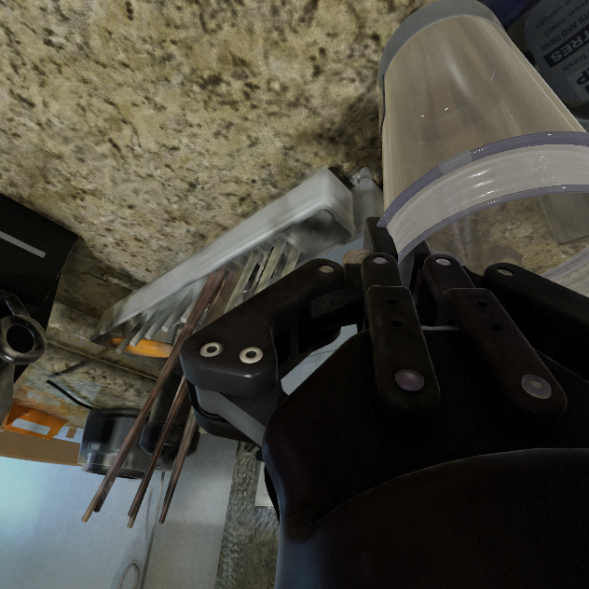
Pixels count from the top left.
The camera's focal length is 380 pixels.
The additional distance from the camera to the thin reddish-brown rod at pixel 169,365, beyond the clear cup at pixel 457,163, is 9 inches.
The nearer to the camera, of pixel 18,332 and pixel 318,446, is pixel 318,446.
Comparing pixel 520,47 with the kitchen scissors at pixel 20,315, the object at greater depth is the kitchen scissors at pixel 20,315.
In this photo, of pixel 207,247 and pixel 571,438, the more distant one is pixel 207,247.
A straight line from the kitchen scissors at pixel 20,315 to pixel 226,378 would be 16 inches long.
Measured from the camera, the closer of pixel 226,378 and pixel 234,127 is pixel 226,378.
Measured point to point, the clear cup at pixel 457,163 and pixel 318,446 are 4 inches apart.
